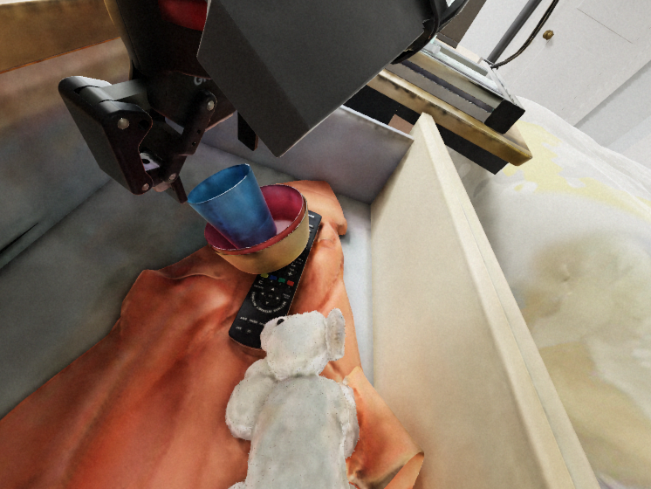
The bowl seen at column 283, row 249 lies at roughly 24.4 centimeters from the camera.
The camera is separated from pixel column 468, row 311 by 18.6 centimeters.
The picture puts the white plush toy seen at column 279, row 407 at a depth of 15.5 centimeters.
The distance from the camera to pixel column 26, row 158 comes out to 21.4 centimeters.
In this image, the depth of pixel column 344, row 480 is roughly 12.5 centimeters.
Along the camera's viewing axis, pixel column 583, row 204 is 56.5 centimeters out.
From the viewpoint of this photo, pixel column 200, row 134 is 15.3 centimeters away.
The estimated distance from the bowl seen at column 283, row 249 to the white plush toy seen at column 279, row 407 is 13.8 centimeters.
